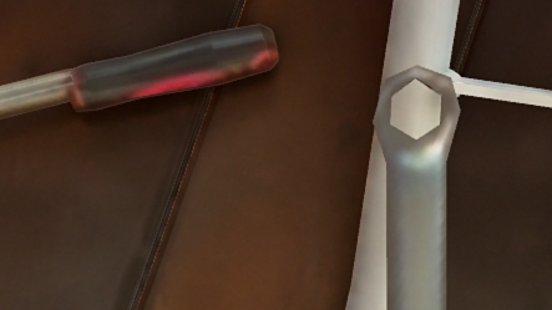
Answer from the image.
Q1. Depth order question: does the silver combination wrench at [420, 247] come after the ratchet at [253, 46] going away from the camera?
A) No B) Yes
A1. A

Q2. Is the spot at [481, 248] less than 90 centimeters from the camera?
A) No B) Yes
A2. B

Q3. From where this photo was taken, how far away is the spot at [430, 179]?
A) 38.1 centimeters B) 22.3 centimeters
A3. B

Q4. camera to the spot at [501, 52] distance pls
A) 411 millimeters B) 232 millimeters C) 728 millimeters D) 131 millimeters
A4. A

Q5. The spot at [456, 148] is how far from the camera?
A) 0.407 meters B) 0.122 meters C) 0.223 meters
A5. A

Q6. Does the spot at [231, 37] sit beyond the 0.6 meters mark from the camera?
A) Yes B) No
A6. B

